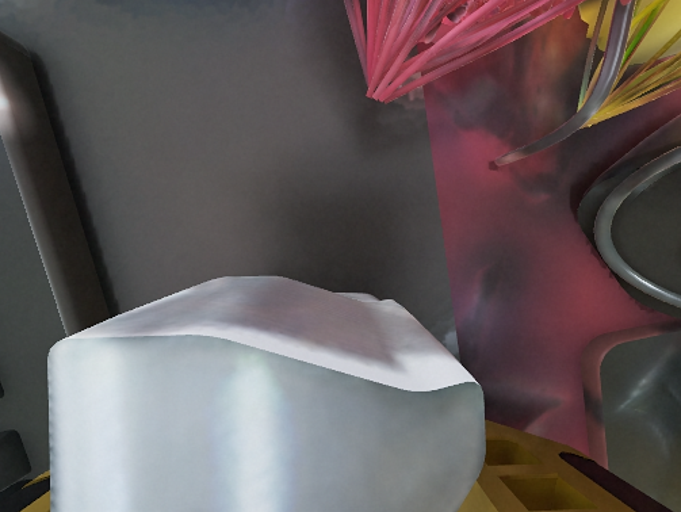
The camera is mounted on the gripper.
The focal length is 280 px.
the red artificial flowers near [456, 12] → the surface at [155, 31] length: 10.9 cm
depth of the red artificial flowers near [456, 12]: 6.4 cm
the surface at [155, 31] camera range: 10.4 cm
